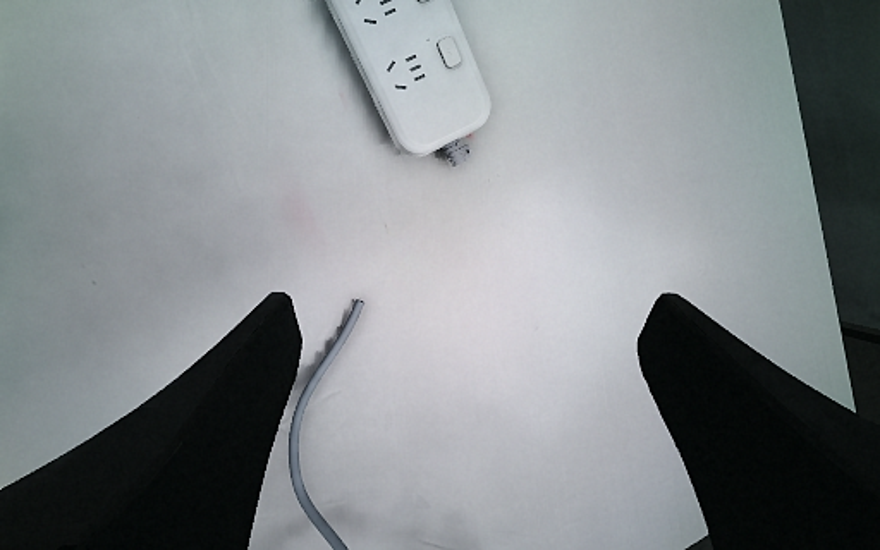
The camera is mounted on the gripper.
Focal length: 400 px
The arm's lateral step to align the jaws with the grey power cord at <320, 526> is 3.4 in to the left.
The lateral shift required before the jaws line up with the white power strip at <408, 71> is 1.2 in to the left.
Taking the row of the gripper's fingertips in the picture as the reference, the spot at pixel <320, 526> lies below it.
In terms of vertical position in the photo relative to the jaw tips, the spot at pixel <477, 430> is further down.
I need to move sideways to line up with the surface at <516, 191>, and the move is 2.0 in to the right.
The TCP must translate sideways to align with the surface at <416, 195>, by 1.1 in to the left.
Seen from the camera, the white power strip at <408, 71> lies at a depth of 10.2 in.
